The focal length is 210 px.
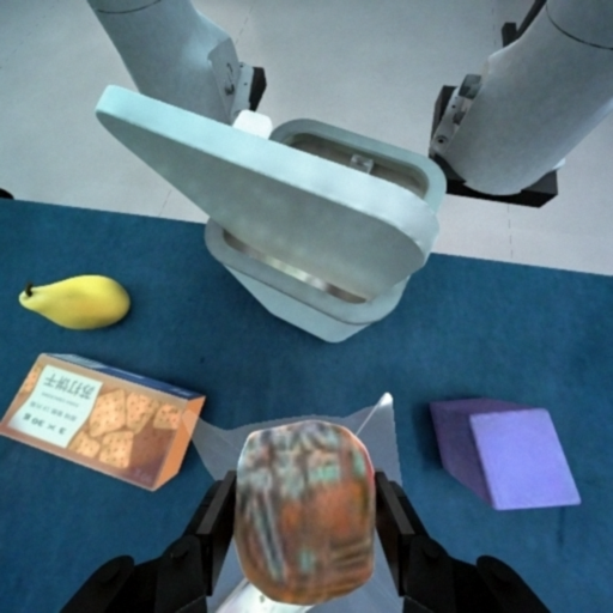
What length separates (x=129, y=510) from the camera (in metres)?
0.242

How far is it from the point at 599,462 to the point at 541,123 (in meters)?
0.378

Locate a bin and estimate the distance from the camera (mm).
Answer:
(284, 198), 57 mm

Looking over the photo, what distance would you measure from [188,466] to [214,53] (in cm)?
56.2

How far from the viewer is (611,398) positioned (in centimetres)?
24.8

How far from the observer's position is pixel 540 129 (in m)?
0.238

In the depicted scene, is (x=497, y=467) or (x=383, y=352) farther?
(x=383, y=352)

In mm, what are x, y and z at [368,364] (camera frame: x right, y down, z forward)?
(79, 75, 272)

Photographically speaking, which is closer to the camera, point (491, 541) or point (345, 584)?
point (345, 584)

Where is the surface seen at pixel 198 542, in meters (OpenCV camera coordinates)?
(-0.038, 0.083, 0.074)

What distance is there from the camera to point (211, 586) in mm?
78

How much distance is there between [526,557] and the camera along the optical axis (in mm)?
214

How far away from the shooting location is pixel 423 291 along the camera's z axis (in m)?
0.294

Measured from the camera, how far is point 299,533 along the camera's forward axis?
0.091m

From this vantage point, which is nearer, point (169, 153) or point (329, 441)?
point (169, 153)

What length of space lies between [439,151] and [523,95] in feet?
0.332

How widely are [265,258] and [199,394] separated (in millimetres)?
189

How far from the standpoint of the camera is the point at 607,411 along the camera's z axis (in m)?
0.244

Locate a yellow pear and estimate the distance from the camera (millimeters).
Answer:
(89, 302), 252 millimeters

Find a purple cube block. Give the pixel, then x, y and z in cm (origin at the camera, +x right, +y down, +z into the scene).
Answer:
(514, 475), at (17.0, 13.9, 17.3)
